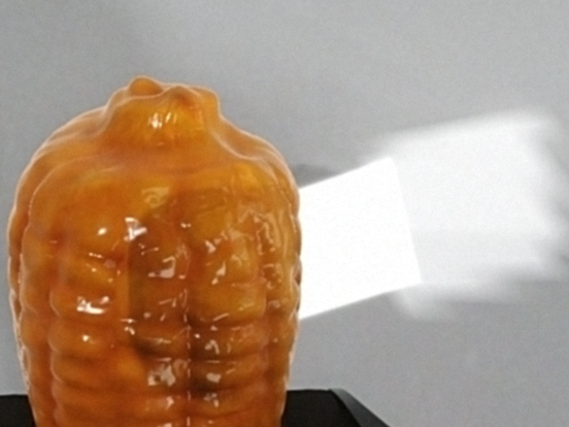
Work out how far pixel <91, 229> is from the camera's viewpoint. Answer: 0.073 m
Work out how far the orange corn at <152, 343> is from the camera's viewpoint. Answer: 0.074 m
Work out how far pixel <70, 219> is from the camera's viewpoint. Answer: 0.074 m
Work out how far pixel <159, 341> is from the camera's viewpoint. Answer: 0.074 m
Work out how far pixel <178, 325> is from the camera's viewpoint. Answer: 0.076 m
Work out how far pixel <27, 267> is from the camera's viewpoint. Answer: 0.078 m
